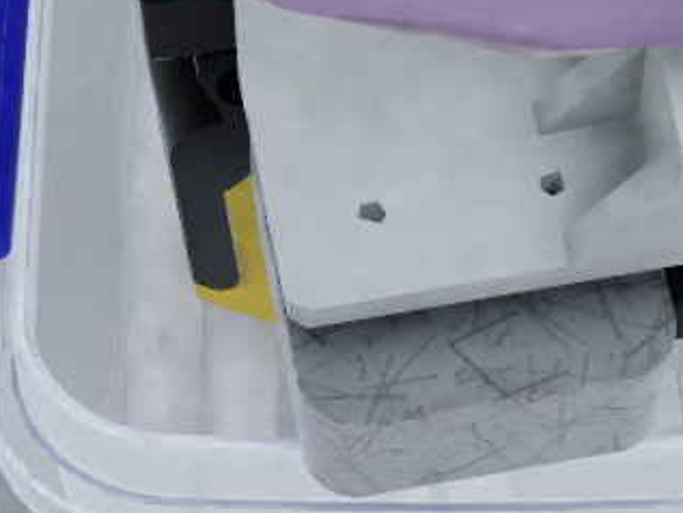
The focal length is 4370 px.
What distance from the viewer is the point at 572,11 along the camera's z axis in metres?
0.420

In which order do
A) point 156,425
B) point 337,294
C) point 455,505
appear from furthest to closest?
1. point 156,425
2. point 455,505
3. point 337,294

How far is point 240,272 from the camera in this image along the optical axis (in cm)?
55.9

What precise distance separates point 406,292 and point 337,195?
0.045 feet

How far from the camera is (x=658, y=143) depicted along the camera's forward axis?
0.463 m

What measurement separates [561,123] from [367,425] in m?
0.039

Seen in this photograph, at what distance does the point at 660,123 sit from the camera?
460 millimetres

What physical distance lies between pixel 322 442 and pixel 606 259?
0.037 meters

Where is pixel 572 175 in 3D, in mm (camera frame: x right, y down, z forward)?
(25, -9, 473)

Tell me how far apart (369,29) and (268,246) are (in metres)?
0.026

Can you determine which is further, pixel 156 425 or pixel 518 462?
pixel 156 425

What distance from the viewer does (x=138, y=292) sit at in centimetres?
59.5

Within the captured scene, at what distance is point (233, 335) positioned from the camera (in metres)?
0.589

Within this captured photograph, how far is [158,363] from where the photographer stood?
58.7 centimetres

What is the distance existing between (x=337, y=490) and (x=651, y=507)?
46 millimetres

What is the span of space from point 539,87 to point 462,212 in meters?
0.017

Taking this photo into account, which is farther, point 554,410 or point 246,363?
point 246,363

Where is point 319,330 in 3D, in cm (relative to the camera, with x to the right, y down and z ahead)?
(-0.2, 0.8, 47.4)

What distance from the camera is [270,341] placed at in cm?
59.1

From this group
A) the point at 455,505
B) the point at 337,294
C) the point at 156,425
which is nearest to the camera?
the point at 337,294

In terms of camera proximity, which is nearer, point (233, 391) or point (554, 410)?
point (554, 410)

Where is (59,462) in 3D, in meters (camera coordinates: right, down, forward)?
(-0.034, 0.025, 0.522)

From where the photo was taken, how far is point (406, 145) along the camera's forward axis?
474 millimetres
